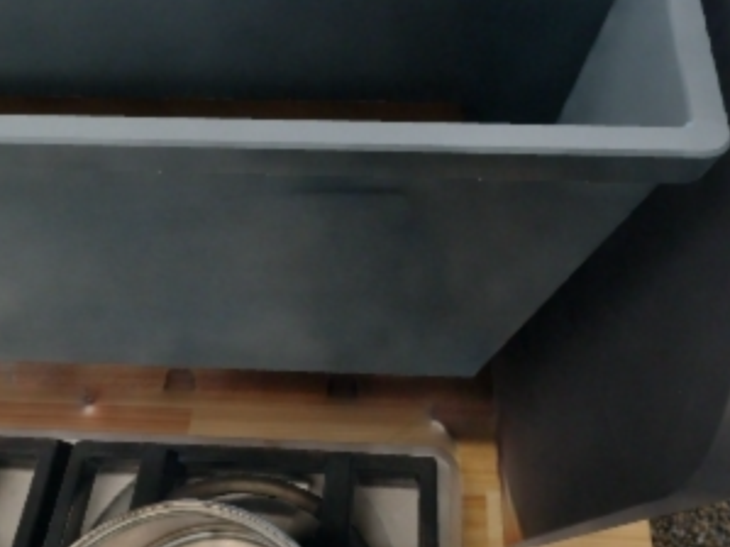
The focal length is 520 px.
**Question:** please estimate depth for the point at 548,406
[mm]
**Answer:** 143mm

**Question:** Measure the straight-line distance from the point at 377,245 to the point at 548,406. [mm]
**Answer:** 82mm

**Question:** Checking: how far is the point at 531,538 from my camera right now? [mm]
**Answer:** 154mm

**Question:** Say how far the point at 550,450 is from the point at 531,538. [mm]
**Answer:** 36mm

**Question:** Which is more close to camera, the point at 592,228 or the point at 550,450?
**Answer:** The point at 592,228

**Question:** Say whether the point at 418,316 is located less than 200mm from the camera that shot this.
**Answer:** Yes

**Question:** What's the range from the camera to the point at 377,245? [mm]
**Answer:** 94mm

